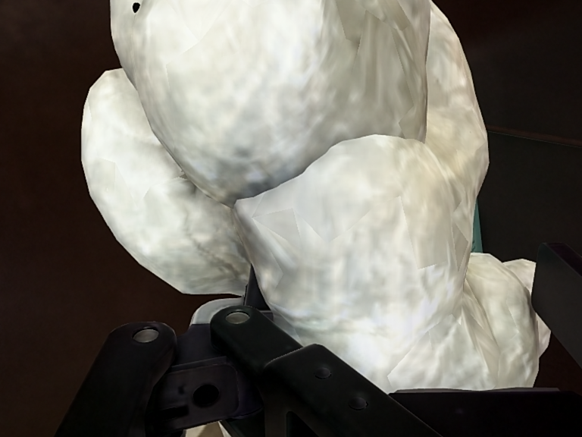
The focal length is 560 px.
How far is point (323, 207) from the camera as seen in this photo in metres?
0.11

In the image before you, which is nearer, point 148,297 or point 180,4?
point 180,4

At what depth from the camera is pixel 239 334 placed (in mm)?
111

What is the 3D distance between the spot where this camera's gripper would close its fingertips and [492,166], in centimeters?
21.5

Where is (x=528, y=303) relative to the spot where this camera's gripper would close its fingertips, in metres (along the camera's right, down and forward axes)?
(0.038, 0.013, -0.003)

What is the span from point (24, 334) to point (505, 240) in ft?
0.99

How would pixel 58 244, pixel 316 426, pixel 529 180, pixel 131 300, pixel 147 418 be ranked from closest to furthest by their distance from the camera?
pixel 316 426 → pixel 147 418 → pixel 58 244 → pixel 131 300 → pixel 529 180

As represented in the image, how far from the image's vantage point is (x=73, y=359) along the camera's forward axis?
23.9cm

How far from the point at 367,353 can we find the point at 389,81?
0.06 metres

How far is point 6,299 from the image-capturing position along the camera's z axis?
0.717ft

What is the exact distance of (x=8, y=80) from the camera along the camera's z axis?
202 millimetres

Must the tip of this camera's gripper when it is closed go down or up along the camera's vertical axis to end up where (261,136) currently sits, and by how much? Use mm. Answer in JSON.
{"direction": "up", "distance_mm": 28}

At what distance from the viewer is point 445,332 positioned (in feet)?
0.42

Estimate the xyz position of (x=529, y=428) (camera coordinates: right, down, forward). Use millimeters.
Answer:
(38, 34, 89)

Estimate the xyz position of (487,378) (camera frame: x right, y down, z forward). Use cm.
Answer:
(4.8, 3.9, 13.5)

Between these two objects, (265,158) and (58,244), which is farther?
(58,244)

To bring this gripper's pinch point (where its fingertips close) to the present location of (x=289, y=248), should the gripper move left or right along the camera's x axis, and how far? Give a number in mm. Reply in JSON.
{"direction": "left", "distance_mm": 35}

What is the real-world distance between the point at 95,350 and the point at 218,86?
0.18 metres

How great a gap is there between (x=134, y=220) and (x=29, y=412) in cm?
13.7

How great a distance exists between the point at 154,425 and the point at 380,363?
0.157ft

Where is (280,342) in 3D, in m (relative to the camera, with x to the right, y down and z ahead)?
(-0.002, 0.024, 0.109)

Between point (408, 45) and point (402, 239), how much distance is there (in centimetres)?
4.7

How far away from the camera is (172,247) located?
151mm

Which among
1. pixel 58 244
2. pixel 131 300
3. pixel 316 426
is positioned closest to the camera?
pixel 316 426

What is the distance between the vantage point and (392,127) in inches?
4.69

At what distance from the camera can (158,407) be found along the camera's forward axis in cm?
11.2

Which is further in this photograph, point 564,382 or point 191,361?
point 564,382
